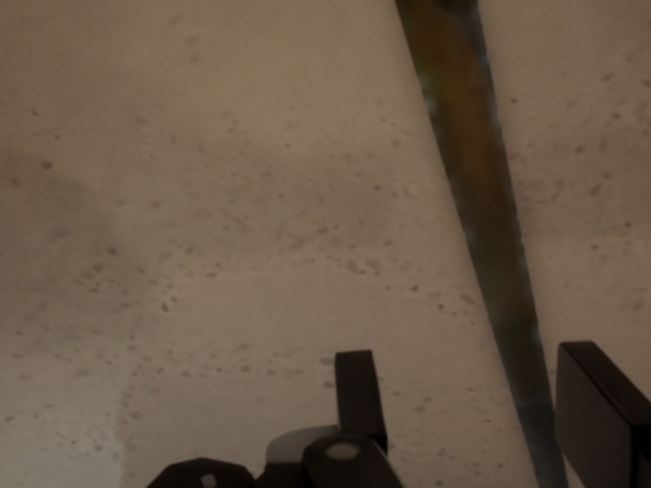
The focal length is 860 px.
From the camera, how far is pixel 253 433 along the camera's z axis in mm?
324

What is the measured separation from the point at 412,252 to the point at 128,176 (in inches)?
3.62

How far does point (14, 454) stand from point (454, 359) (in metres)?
0.171

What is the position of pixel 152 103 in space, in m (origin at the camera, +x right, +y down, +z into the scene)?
(-0.050, -0.040, 0.247)

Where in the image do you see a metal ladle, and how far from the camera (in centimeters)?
[481,195], 26.1 centimeters

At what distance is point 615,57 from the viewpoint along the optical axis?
0.784ft

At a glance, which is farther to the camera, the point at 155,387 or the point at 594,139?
the point at 155,387

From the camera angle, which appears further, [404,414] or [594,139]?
[404,414]

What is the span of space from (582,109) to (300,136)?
0.083m

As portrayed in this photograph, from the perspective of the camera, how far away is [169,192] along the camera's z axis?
264mm

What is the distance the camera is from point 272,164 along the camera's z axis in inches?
10.18

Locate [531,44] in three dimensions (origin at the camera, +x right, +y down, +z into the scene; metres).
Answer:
(0.057, -0.055, 0.237)

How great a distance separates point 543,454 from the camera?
328mm

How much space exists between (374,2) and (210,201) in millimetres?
80

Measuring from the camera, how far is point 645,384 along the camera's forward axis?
1.020 feet

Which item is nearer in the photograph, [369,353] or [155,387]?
[369,353]

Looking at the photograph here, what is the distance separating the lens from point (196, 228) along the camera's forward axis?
0.272 meters

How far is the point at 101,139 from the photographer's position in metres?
0.254
